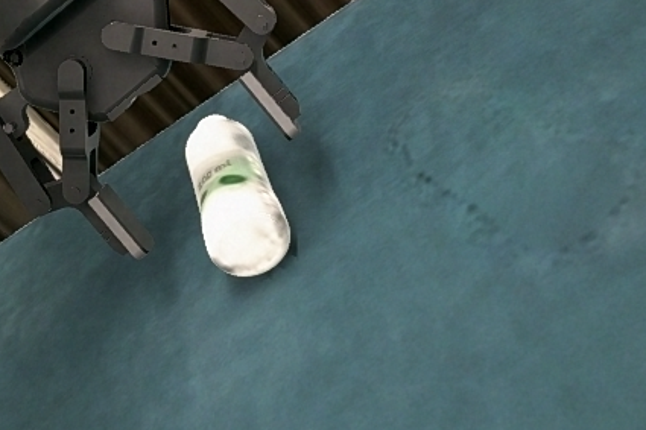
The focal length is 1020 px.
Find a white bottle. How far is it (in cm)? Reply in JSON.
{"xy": [233, 160], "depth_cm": 49.2}
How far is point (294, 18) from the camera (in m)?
1.056
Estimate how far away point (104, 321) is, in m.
0.537
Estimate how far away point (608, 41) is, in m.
0.423
